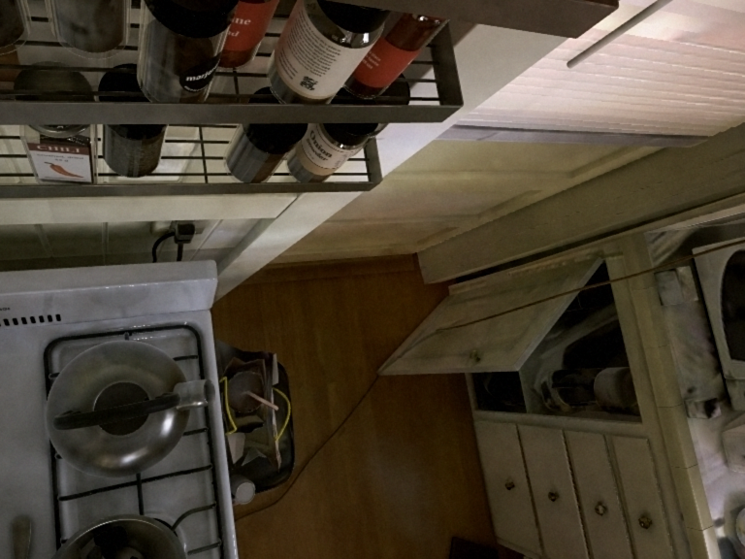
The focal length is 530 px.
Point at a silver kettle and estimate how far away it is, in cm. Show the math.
Location: (104, 403)
Endpoints: (70, 362), (171, 450)
Span in the image = sqrt((171 - 70)^2 + (450 - 362)^2) = 134 px
Real span: about 17.9 cm
Distance = focal length * real span / span in the image = 530 * 17.9 / 134 = 70.8 cm
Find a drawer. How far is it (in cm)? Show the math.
Location: (509, 486)
Endpoints: (494, 422), (519, 546)
Span in the image = sqrt((519 - 494)^2 + (546 - 422)^2) = 126 px
Real span: about 45.6 cm
Distance = focal length * real span / span in the image = 530 * 45.6 / 126 = 191.8 cm
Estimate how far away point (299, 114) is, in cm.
33.4
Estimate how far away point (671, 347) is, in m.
1.385
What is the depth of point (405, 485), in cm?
198.4
